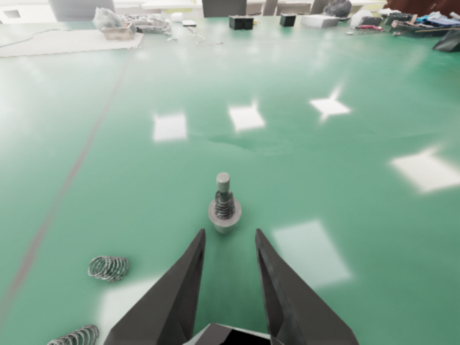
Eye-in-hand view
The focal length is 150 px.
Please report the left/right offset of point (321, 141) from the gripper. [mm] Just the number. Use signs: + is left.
-152

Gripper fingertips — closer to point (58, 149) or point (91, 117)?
point (58, 149)

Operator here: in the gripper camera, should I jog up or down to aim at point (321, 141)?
up

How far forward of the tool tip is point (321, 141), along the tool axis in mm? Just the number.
153

